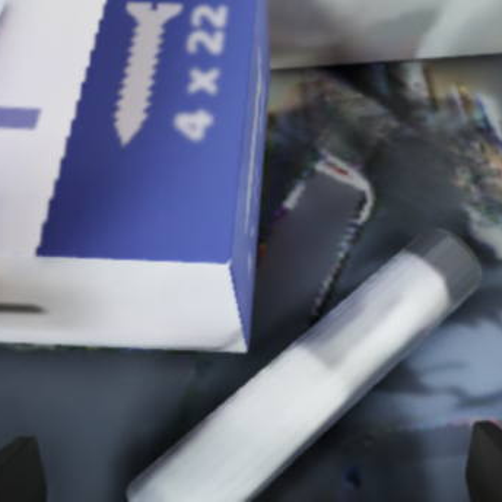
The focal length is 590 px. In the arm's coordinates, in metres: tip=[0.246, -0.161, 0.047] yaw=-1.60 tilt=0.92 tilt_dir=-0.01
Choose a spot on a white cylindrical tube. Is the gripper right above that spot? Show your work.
White cylindrical tube: at (330, 348)
Going straight down, the gripper lands at: (260, 457)
Offset right in the picture ≈ 0.013 m
Offset up in the picture ≈ 0.019 m
Picture right, in the arm's axes = (cos(yaw), sin(yaw)) = (cos(-1.60), sin(-1.60)) = (-0.029, -1.000)
Picture up, in the arm's axes = (-sin(yaw), cos(yaw)) = (1.000, -0.029)
Move = offset right × picture right + offset up × picture up = 0.013 × (-0.029, -1.000) + 0.019 × (1.000, -0.029) = (0.019, -0.014) m
New position = tip + move = (0.246, -0.161) + (0.019, -0.014) = (0.265, -0.175) m
Length of the move = √(0.019² + (-0.014)²) = 0.024 m
Lined up (within 0.02 m)? 0.024 ≥ 0.02, so no
